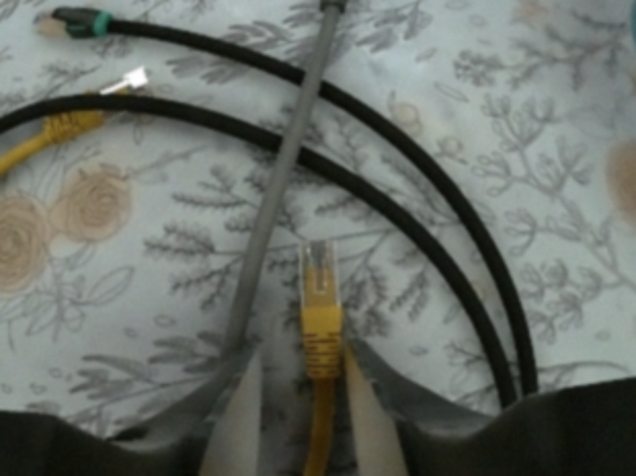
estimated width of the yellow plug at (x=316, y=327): 1.3 centimeters
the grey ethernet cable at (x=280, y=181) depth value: 13.8 centimeters
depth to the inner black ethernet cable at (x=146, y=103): 14.3 centimeters
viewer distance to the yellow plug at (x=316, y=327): 14.3 centimeters
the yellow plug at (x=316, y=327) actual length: 4.3 centimeters
